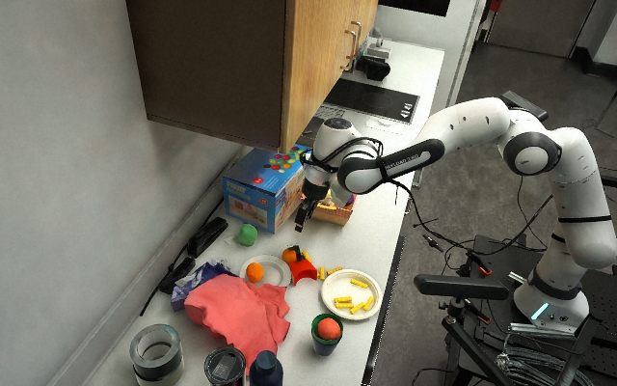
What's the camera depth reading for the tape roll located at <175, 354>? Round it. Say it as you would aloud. One hundred three centimetres.
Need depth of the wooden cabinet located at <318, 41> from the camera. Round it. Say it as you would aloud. Ninety-eight centimetres.
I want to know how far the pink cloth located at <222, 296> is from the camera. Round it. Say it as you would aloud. One hundred seventeen centimetres.
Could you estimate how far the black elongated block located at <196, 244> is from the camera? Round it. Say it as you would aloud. One hundred thirty-six centimetres.
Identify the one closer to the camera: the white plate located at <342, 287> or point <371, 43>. The white plate located at <342, 287>.
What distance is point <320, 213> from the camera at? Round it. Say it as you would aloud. One hundred fifty-two centimetres.
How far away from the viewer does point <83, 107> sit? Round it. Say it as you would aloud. Eighty-four centimetres.
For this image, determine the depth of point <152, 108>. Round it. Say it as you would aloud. One hundred two centimetres.
